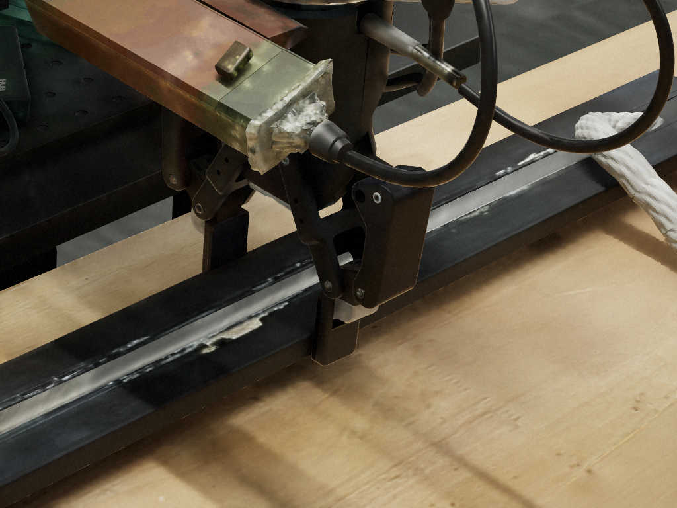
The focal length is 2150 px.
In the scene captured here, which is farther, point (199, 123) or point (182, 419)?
point (182, 419)

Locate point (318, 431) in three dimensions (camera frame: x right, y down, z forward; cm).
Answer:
(-0.9, 7.5, 91.6)

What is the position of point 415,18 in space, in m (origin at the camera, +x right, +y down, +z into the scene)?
(0.045, -0.137, 1.249)

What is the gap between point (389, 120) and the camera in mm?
2758

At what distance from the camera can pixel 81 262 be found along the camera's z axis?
101.5 cm

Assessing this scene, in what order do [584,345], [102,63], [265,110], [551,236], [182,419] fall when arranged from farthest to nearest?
[551,236] > [584,345] > [182,419] > [102,63] > [265,110]

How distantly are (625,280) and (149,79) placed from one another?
319mm

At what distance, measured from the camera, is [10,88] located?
42.88 inches

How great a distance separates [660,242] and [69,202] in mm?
293

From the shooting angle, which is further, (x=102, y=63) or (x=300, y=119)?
(x=102, y=63)

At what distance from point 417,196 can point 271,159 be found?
10.5 centimetres

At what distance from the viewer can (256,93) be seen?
2.585ft

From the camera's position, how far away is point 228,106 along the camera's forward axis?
2.579 ft

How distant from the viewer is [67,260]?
94.66 inches

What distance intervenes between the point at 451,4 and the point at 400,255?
12.9 centimetres

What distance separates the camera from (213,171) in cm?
93.7

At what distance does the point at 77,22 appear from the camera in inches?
32.80

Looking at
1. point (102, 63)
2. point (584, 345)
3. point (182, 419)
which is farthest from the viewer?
point (584, 345)

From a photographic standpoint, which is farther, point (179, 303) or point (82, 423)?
point (179, 303)

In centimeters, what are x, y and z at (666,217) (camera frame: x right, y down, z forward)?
(15.9, -1.7, 104.4)

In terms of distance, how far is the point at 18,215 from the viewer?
3.383 feet

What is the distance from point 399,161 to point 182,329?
0.231m

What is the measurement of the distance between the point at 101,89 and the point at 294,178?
0.837ft
